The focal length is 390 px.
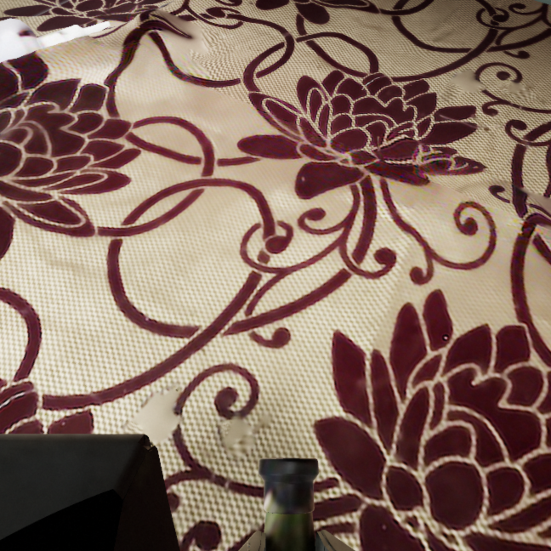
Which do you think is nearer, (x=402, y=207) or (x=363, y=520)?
(x=363, y=520)

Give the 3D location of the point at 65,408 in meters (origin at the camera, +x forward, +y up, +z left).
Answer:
(0.197, -0.067, 0.106)

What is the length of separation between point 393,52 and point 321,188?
17.7 centimetres

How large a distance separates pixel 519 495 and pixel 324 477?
0.09 metres

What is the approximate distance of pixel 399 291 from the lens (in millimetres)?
217

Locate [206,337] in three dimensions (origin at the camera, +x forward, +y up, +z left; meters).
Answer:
(0.215, -0.034, 0.038)

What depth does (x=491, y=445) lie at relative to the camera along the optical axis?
19.0 cm

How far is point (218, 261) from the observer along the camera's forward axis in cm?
23.6

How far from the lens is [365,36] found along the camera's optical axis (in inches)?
13.94

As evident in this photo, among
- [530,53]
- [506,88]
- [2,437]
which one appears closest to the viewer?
[2,437]

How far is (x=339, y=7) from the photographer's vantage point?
376 mm

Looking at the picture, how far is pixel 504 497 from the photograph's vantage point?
0.18m

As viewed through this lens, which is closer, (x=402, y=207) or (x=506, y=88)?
(x=402, y=207)

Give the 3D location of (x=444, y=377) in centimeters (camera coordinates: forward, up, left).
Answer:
(20.5, -5.3, -8.8)

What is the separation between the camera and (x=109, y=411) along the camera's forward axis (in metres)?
0.20

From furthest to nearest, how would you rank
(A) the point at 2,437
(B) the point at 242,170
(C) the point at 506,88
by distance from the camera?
(C) the point at 506,88, (B) the point at 242,170, (A) the point at 2,437

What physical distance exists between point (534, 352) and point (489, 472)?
0.227ft

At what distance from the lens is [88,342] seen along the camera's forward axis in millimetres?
212

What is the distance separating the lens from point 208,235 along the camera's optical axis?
0.24 m

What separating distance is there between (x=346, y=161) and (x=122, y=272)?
0.554 ft

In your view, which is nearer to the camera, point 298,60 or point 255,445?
point 255,445

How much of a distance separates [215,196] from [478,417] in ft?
0.65

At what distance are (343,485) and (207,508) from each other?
0.06m
